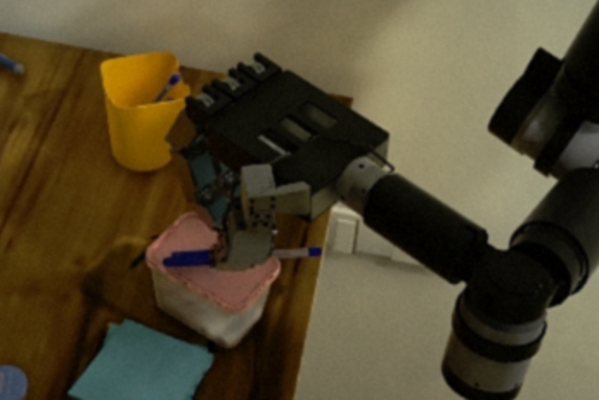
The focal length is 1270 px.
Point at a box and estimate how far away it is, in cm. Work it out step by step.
Position in the image: (212, 326)
Opposite edges: (157, 303), (259, 318)
Size in pixels = √((259 − 157)² + (318 − 303)²) = 103 px
True size ≈ 9.7 cm
Distance = focal length × true size / size in pixels = 1270 × 9.7 / 103 = 119.6 cm
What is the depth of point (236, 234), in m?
1.017
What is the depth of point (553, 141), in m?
1.168
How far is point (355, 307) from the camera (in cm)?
168.7
